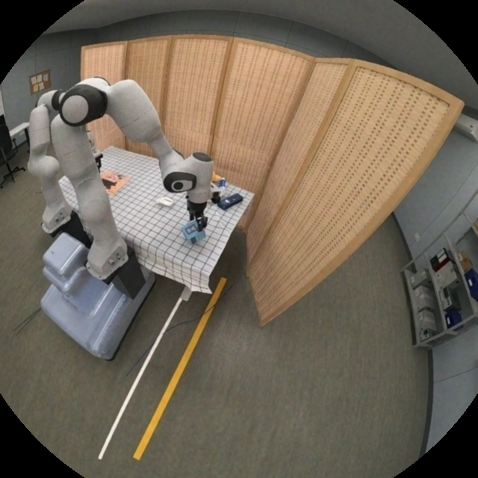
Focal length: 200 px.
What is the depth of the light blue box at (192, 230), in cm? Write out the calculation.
Real size ≈ 9.4 cm
Edge pixels: (188, 223), (199, 241)
Size in the image = √((199 − 188)² + (241 − 223)²) = 21 px
Distance from the camera = focal length × real size / size in the image = 200 × 9.4 / 21 = 89.5 cm
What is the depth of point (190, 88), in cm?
111.7
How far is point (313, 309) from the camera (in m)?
1.645
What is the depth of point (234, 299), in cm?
157.0
